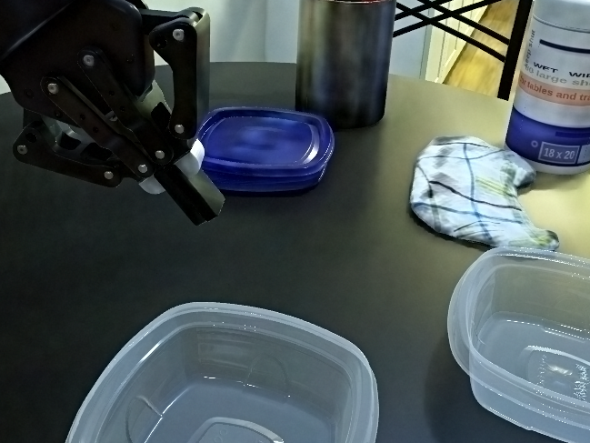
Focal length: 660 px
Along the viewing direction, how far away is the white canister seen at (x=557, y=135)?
765 millimetres

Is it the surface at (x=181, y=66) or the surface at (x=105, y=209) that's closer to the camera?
The surface at (x=181, y=66)

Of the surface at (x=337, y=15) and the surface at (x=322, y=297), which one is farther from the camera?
The surface at (x=337, y=15)

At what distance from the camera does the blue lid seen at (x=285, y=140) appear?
787 millimetres

